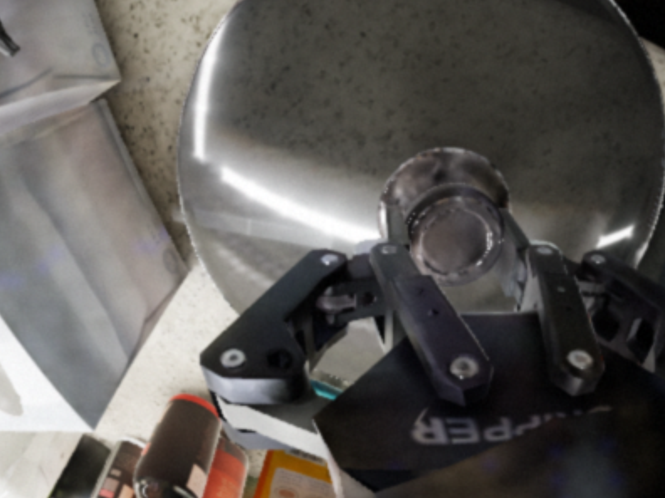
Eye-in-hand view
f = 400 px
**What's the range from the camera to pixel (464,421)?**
Approximately 69 millimeters

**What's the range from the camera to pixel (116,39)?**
Approximately 183 millimeters

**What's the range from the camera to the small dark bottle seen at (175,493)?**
Approximately 227 millimeters

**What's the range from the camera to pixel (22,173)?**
Approximately 133 millimeters

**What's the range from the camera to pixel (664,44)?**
Approximately 178 millimeters

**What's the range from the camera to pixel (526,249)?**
Approximately 127 millimeters

